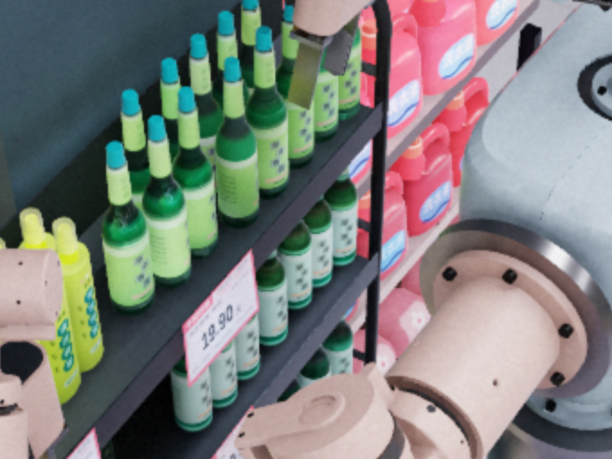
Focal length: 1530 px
Check whether the distance from the camera to the spot at pixel column 89, row 159 is below 0.7 meters. Return a boolean.
false
Figure out whether the green glass bottle near column 161, row 224 or the spot at pixel column 240, row 391 is nearer the camera. Answer in a sentence.
In the comparison between the spot at pixel column 240, row 391 and the green glass bottle near column 161, row 224, the closer to the camera is the green glass bottle near column 161, row 224.
Camera distance of the spot at pixel column 497, row 105? Answer in a sentence.
From the viewpoint of this photo, the spot at pixel column 497, row 105 is 1.21 meters away.
